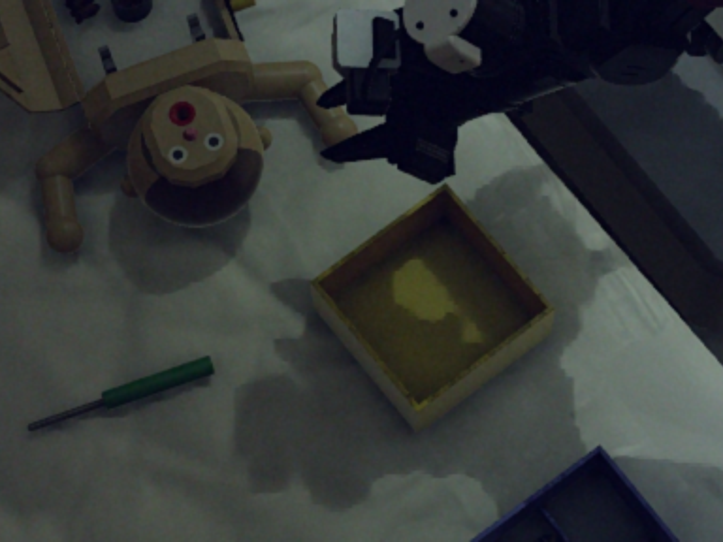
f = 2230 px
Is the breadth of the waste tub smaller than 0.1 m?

No.

